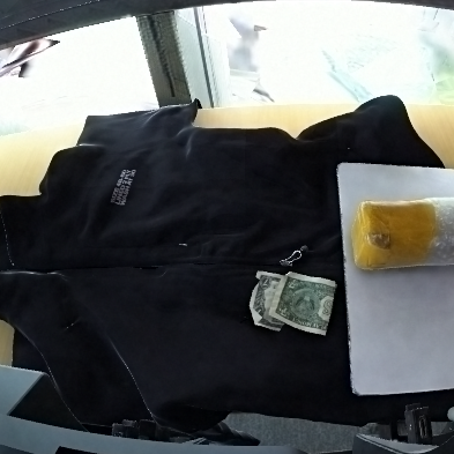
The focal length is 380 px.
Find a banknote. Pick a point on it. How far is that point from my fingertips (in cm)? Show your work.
Where the fingertips would meet: pixel (281, 446), depth ≈ 14.0 cm
Banknote: pixel (305, 303), depth ≈ 40.5 cm
Ahead = object depth - fingertip depth = 40.5 - 14.0 = 26.5 cm
Right of the fingertips ≈ 2.6 cm
Down from the fingertips ≈ -0.7 cm
Total distance = √(ahead² + right² + down²) = √(26.5² + 2.6² + (-0.7)²) = 26.6 cm
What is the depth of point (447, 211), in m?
0.39
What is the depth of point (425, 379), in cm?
34.9
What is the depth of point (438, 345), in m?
0.37
